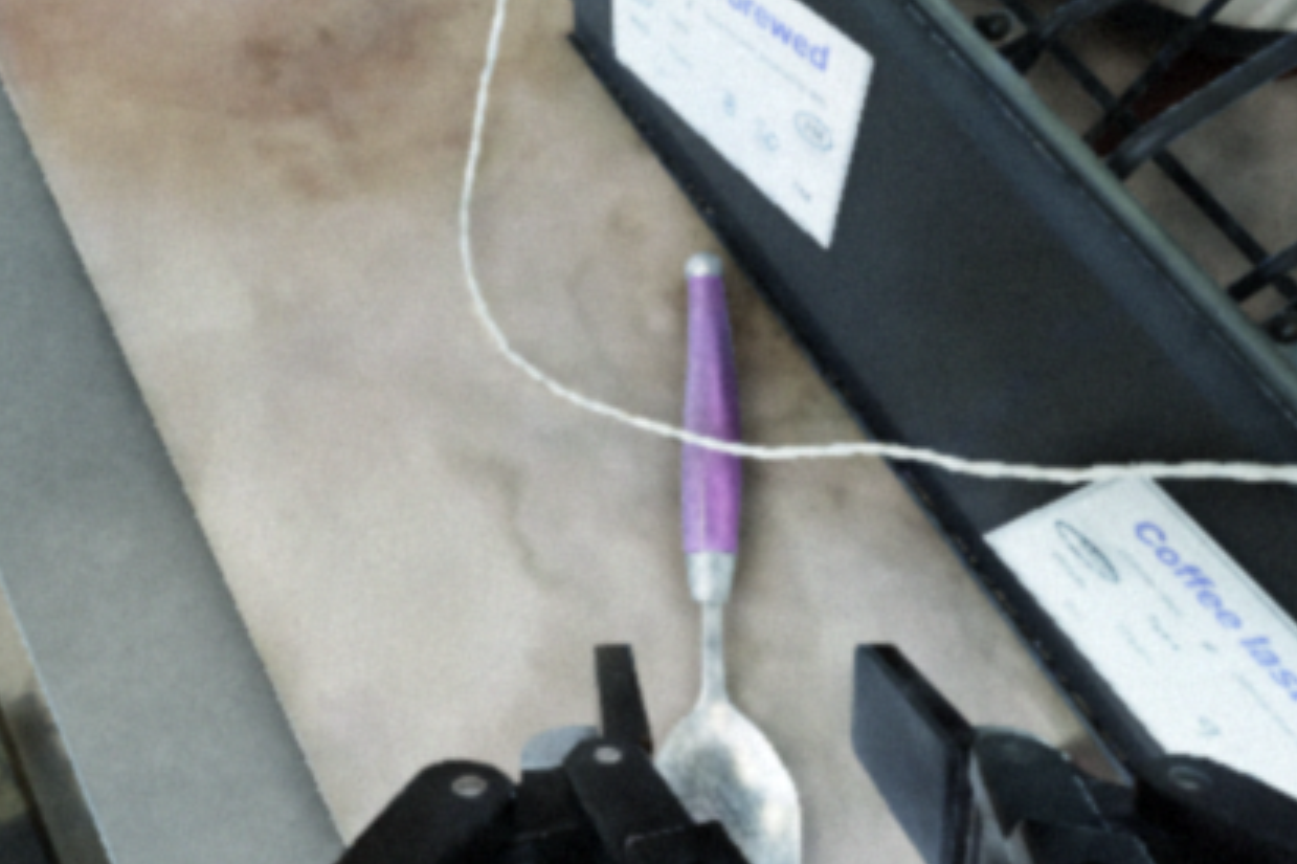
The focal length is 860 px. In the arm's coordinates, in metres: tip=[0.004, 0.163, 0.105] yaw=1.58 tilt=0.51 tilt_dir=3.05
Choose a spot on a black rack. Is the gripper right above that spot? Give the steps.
Black rack: pixel (774, 26)
Spot straight below the gripper: (688, 704)
Offset right in the image ≈ 0.012 m
Offset up in the image ≈ 0.133 m
Image right, in the arm's axes = (cos(yaw), sin(yaw)) = (cos(1.58), sin(1.58)) = (-0.009, 1.000)
Image up, in the arm's axes = (-sin(yaw), cos(yaw)) = (-1.000, -0.009)
Move = offset right * image right + offset up * image up = 0.012 * (-0.009, 1.000) + 0.133 * (-1.000, -0.009) = (-0.133, 0.011) m
Target = tip + move = (0.004, 0.163) + (-0.133, 0.011) = (-0.129, 0.174) m
Distance to move = sqrt((-0.133)^2 + 0.011^2) = 0.133 m
Lined up (within 0.02 m)? 0.133 >= 0.02, so no
